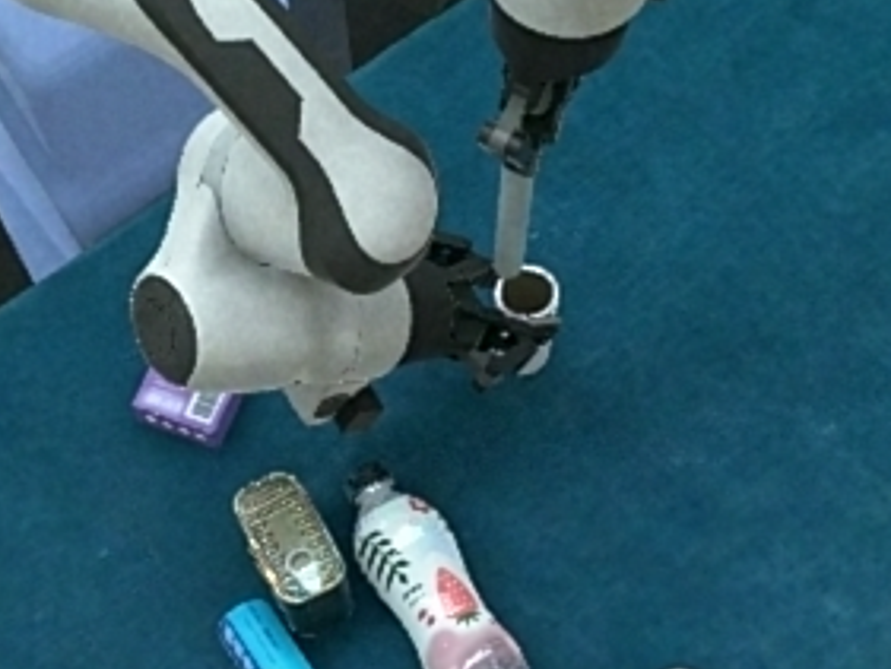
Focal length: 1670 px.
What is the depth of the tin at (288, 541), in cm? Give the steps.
True size ≈ 12.6 cm
Opposite edges: (259, 482), (332, 627)
Size in pixels = sqrt((332 - 259)^2 + (627 - 482)^2) = 162 px
Distance from the camera = focal length * true size / size in pixels = 1670 * 12.6 / 162 = 129.9 cm
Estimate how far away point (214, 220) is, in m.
1.014
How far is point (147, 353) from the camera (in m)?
1.044
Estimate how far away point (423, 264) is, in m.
1.140
